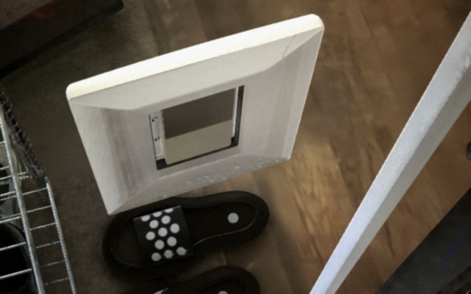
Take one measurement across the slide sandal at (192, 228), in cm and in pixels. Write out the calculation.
Actual size ≈ 29.6 cm
Endpoints: (101, 256), (267, 206)
Size in the image = sqrt((267 - 101)^2 + (256 - 206)^2) = 173 px
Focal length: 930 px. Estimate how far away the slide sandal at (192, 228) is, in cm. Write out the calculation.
Distance = focal length * actual size / size in the image = 930 * 29.6 / 173 = 159.1 cm
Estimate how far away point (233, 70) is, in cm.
28.7
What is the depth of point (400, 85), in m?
1.718
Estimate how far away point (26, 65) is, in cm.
169.8
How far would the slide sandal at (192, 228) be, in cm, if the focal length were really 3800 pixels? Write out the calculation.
Distance = focal length * actual size / size in the image = 3800 * 29.6 / 173 = 650.2 cm
